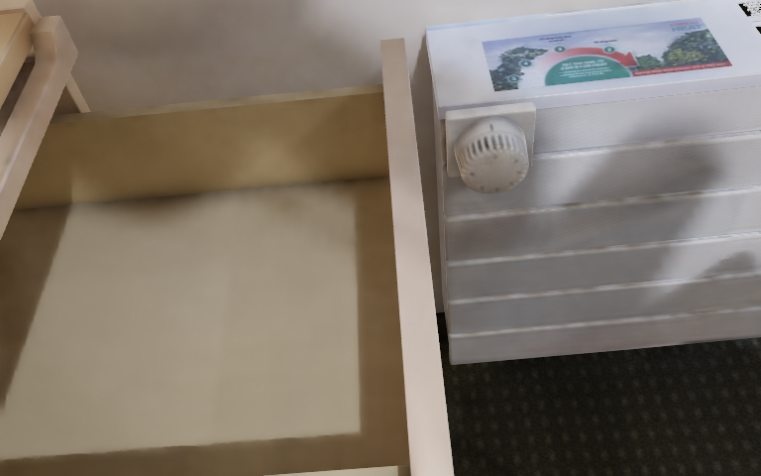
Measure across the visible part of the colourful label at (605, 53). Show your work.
Physical span ~ 20.4 cm
Endpoints: (488, 66), (716, 41)
Apparent span = sqrt((716 - 488)**2 + (66 - 41)**2) = 229 px
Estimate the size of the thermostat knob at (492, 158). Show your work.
Physical span ~ 6.7 cm
Endpoints: (483, 119), (501, 192)
Apparent span = sqrt((501 - 483)**2 + (192 - 119)**2) = 75 px
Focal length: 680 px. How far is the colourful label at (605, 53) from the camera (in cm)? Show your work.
Depth = focal length * physical span / apparent span = 680 * 20.4 / 229 = 60.6 cm
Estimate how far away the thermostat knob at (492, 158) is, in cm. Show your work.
Depth = focal length * physical span / apparent span = 680 * 6.7 / 75 = 60.7 cm
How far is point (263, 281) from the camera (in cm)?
56.2
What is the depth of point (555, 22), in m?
0.655
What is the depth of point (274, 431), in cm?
47.5
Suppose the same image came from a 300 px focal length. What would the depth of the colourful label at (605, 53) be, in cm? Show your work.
Depth = focal length * physical span / apparent span = 300 * 20.4 / 229 = 26.7 cm
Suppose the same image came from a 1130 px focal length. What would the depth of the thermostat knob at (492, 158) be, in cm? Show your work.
Depth = focal length * physical span / apparent span = 1130 * 6.7 / 75 = 100.9 cm
